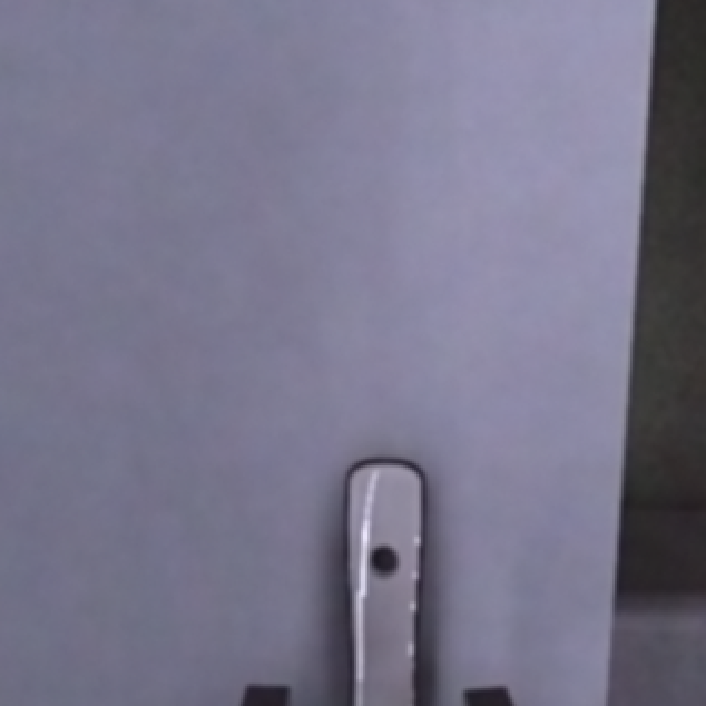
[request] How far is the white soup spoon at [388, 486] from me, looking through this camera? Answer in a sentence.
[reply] The picture puts the white soup spoon at [388, 486] at a depth of 0.214 m.
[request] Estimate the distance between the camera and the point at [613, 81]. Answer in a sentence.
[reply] The depth at the point at [613, 81] is 0.209 m.
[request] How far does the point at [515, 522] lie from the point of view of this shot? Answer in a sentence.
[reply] The range from the camera to the point at [515, 522] is 0.220 m.
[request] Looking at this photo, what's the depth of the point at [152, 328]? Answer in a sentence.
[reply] The point at [152, 328] appears at a camera distance of 0.213 m.
